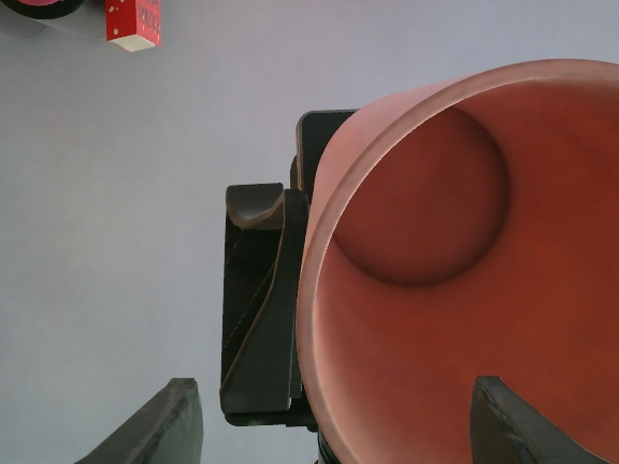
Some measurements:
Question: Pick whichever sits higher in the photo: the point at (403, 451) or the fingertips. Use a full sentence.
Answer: The fingertips are higher in the photo.

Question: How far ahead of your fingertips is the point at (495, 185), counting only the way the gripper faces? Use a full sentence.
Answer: The forward offset of the point at (495, 185) from the gripper's fingertips along the gripper's axis is 12.3 centimetres.

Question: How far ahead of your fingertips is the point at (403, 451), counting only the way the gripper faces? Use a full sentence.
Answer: The forward offset of the point at (403, 451) from the gripper's fingertips along the gripper's axis is 1.4 centimetres.

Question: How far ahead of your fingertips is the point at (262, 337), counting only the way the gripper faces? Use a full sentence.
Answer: The forward offset of the point at (262, 337) from the gripper's fingertips along the gripper's axis is 8.5 centimetres.

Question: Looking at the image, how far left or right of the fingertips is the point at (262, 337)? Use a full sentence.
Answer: The off-center distance of the point at (262, 337) from the gripper centerline is 1.9 centimetres left.

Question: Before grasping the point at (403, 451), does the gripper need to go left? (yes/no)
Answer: No.

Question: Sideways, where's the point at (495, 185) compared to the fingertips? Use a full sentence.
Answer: With respect to the gripper tips, the lateral displacement of the point at (495, 185) is 5.0 centimetres right.

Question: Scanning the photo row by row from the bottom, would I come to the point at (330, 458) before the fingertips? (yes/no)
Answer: Yes.

